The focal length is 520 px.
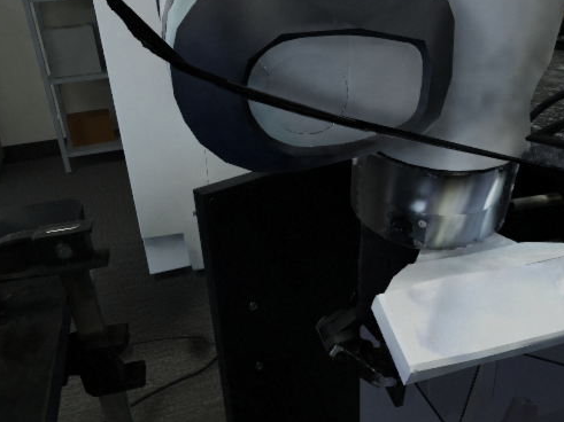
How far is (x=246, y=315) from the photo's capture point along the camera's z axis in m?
0.520

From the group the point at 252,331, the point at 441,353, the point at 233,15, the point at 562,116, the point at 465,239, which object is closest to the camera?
the point at 233,15

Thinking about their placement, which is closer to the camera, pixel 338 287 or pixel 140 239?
pixel 338 287

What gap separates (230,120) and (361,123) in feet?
0.161

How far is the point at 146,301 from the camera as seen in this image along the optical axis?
1797 millimetres

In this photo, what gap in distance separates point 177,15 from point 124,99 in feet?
4.830

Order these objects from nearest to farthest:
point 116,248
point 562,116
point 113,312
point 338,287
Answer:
point 562,116 → point 338,287 → point 113,312 → point 116,248

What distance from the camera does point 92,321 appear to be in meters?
0.335

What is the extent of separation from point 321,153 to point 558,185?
60.3 centimetres

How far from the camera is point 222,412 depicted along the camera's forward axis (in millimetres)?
1313

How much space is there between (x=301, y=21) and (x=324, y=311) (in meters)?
0.449

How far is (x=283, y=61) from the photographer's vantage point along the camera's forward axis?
18.5 cm

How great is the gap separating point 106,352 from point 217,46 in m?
0.230

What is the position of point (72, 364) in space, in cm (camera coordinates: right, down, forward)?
(-13.7, 10.0, 34.3)

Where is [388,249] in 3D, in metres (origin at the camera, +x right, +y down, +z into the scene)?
(0.060, 0.021, 0.292)

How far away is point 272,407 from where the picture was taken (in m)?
0.586

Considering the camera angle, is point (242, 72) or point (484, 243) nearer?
point (242, 72)

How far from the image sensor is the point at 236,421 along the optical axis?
0.558 meters

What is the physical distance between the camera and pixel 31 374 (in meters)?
0.265

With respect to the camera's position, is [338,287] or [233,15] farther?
[338,287]

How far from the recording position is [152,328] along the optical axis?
1.652 metres

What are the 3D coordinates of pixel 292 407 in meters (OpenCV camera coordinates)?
(0.012, 0.228, 0.606)

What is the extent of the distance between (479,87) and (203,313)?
5.151 feet
